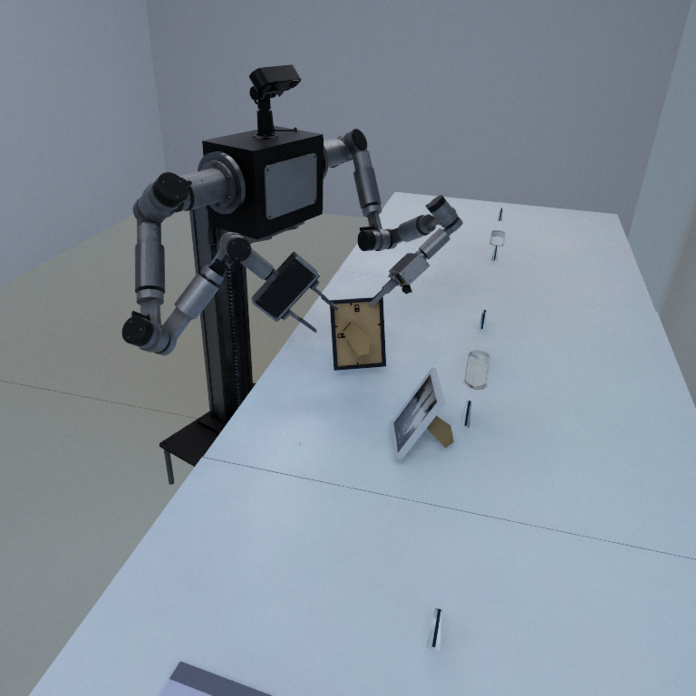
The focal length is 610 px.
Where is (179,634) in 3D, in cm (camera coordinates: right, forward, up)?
(-29.2, 106.4, -49.8)

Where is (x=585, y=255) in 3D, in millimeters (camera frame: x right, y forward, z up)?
(1058, 2724, 413)

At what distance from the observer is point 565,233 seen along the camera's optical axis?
9.750ft

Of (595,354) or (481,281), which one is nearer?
(595,354)

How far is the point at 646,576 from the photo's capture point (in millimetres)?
1202

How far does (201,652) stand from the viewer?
103.8 centimetres

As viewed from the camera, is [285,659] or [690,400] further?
[690,400]

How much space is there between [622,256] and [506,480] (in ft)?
5.574

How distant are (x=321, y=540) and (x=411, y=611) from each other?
23.6 centimetres

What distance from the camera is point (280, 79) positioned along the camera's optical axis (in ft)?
5.026

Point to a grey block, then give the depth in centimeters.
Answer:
[435,622], 103.3 centimeters

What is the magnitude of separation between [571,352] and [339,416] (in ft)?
2.723

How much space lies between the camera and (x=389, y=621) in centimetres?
109.9

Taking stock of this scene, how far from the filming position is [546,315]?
86.07 inches

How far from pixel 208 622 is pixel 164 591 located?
11.4 cm

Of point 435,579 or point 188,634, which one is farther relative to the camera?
point 435,579

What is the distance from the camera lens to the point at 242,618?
3.594 ft

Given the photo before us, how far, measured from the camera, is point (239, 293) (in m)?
2.041
